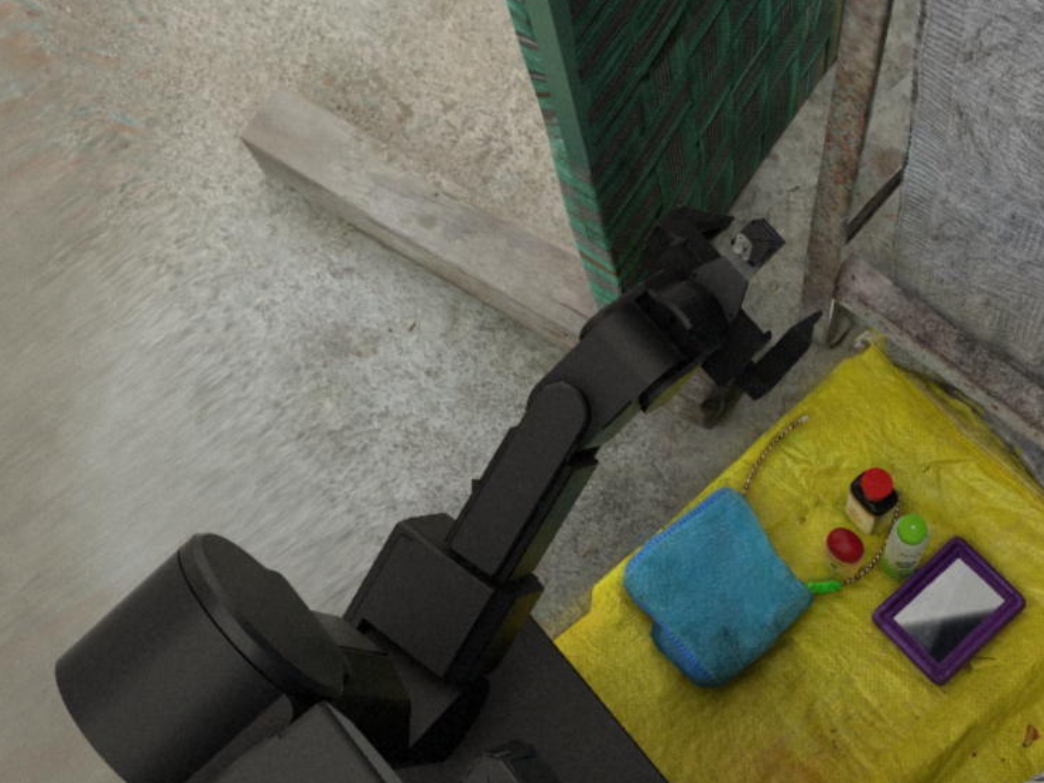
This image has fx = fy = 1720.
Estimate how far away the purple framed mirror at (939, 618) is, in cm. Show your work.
Physical span ≈ 11.8 cm
Endpoints: (904, 654), (991, 566)
Apparent span = sqrt((991 - 904)^2 + (654 - 566)^2) = 124 px
Distance from the camera = focal length * physical span / apparent span = 1720 * 11.8 / 124 = 163.7 cm
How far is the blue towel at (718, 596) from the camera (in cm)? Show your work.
Physical span ≈ 14.5 cm
Endpoints: (667, 527), (761, 654)
Apparent span = sqrt((761 - 667)^2 + (654 - 527)^2) = 158 px
Distance from the camera = focal length * physical span / apparent span = 1720 * 14.5 / 158 = 157.8 cm
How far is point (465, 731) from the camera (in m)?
1.322
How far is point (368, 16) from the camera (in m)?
1.882
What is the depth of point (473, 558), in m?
1.229
